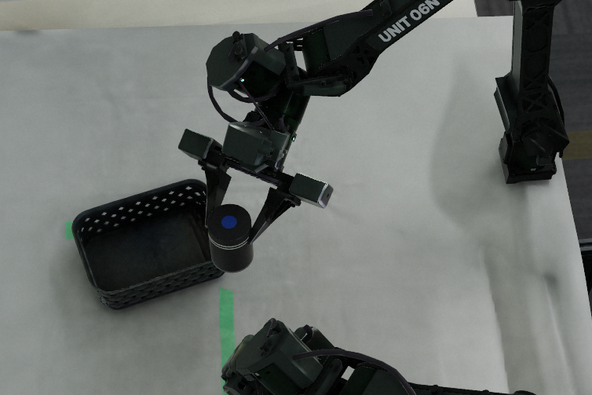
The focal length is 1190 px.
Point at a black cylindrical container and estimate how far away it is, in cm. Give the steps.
Position in the image: (224, 239)
Edge pixels: (209, 240), (248, 237)
Size in pixels = sqrt((248 - 209)^2 + (240 - 237)^2) = 39 px
Actual size ≈ 4.8 cm
Depth = focal length * actual size / size in pixels = 1190 * 4.8 / 39 = 146.5 cm
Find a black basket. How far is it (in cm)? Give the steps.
Position in the image: (159, 241)
Edge pixels: (134, 194), (167, 294)
Size in pixels = sqrt((167 - 134)^2 + (294 - 194)^2) = 105 px
Actual size ≈ 14.5 cm
Depth = focal length * actual size / size in pixels = 1190 * 14.5 / 105 = 164.3 cm
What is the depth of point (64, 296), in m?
1.624
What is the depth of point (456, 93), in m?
1.785
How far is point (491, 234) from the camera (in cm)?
163.6
